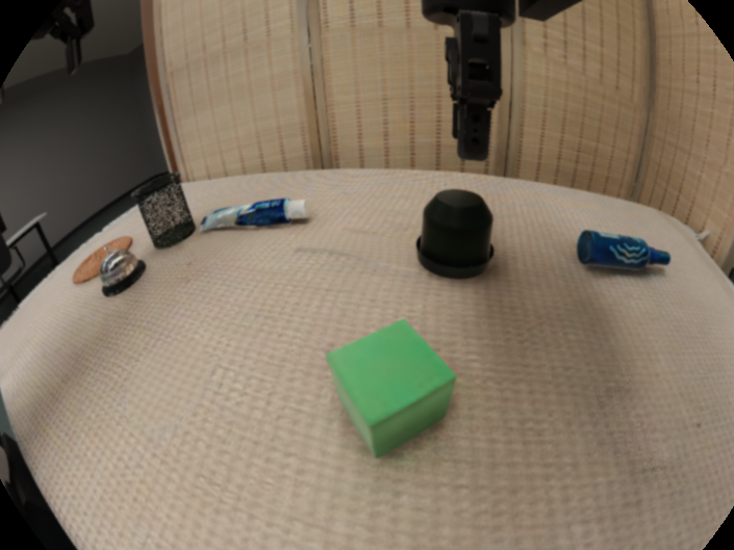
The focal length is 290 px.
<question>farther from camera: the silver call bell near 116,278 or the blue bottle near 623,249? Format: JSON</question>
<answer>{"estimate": "silver call bell"}</answer>
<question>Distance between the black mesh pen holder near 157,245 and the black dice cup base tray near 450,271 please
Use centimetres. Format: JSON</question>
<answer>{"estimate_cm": 44.4}</answer>
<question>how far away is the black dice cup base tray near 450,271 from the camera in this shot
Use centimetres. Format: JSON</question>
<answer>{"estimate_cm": 26.9}</answer>
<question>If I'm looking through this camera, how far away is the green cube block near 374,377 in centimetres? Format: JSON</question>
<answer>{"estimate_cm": 14.0}</answer>
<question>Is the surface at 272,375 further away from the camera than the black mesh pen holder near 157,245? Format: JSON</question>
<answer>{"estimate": false}</answer>
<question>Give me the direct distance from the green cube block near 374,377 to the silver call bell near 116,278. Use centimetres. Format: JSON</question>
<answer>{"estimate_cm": 39.6}</answer>
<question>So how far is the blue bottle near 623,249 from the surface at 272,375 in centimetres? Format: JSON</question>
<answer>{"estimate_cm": 38.2}</answer>
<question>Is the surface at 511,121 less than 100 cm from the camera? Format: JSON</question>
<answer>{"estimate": true}</answer>
